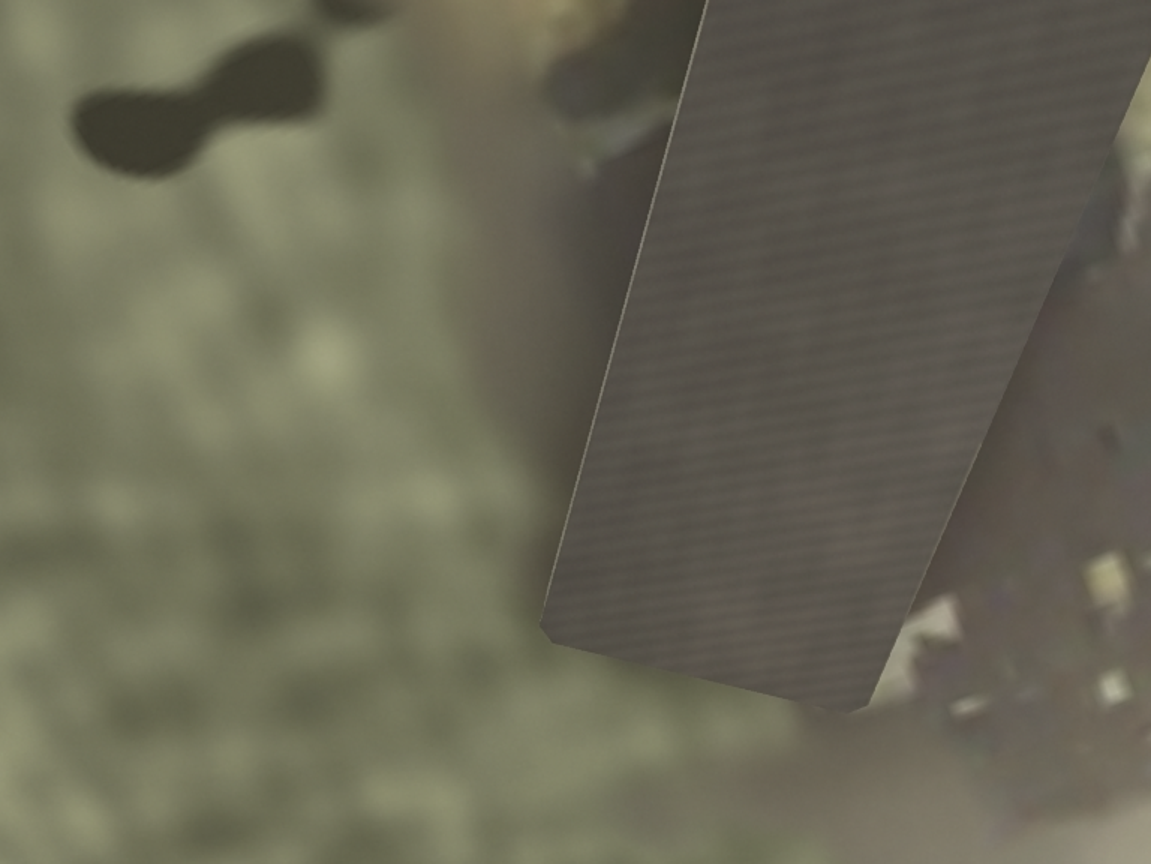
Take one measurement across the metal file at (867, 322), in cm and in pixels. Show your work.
Actual span ~ 2.0 cm
Opposite edges: (635, 260), (1017, 363)
Span in the image = sqrt((1017 - 635)**2 + (363 - 260)**2) = 396 px
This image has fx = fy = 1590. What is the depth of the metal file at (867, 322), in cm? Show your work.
Distance from the camera = focal length * actual span / span in the image = 1590 * 2.0 / 396 = 8.0 cm
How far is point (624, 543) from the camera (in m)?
0.089
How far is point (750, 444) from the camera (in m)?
0.085
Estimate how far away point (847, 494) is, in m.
0.086
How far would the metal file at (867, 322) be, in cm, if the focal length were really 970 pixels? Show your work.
Distance from the camera = focal length * actual span / span in the image = 970 * 2.0 / 396 = 4.9 cm
